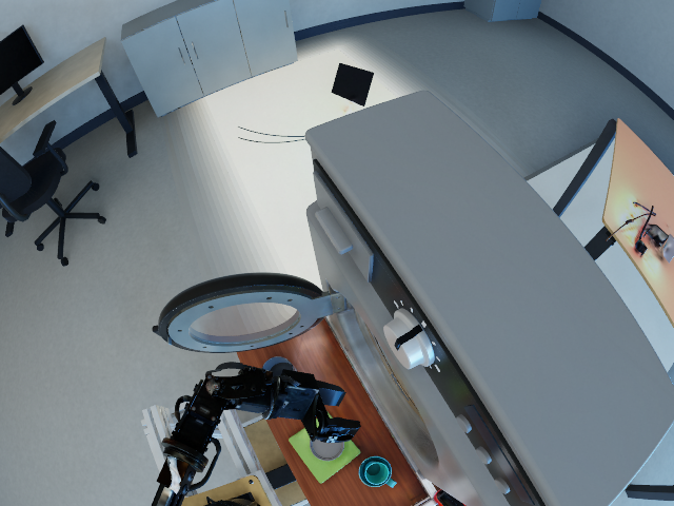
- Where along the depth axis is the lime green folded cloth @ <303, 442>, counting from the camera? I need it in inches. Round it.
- Around 23 inches.
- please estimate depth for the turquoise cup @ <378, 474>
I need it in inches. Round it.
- It's roughly 21 inches from the lens.
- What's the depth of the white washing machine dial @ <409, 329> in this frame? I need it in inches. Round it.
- Roughly 9 inches from the viewpoint.
